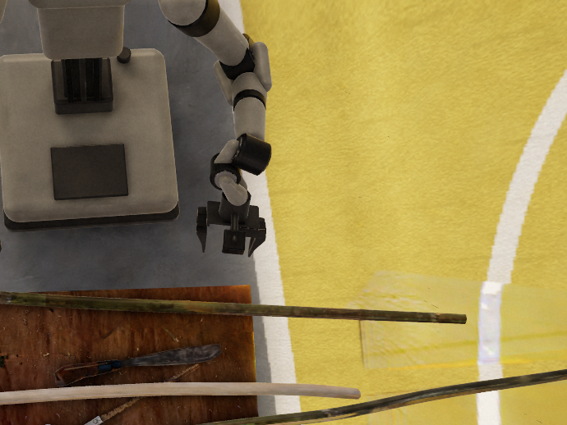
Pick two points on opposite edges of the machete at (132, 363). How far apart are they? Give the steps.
Real span ≈ 35.9 cm
Endpoints: (55, 377), (221, 348)
Span in the image = √((221 - 55)² + (377 - 348)²) = 169 px
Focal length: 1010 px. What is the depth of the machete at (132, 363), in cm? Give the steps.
Depth = focal length × real span / span in the image = 1010 × 35.9 / 169 = 214.6 cm
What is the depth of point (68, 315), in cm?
216.6
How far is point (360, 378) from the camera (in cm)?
292.6
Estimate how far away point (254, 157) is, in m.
1.838
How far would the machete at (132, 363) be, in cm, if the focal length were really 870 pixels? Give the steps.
Depth = focal length × real span / span in the image = 870 × 35.9 / 169 = 184.8 cm
